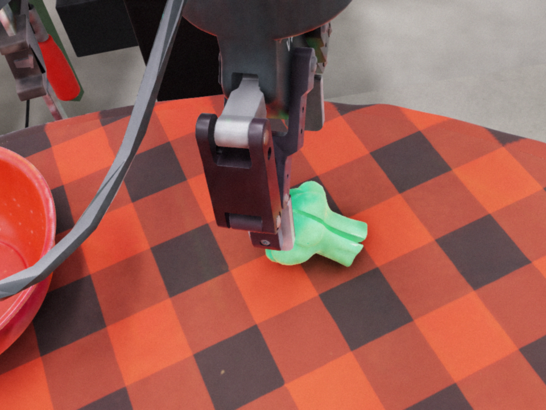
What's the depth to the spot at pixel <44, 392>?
About 345 millimeters.
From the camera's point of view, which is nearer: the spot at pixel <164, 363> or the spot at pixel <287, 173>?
The spot at pixel <287, 173>.
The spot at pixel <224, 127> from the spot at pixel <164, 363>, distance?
About 181 millimeters.
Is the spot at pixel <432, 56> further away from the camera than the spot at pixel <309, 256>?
Yes.
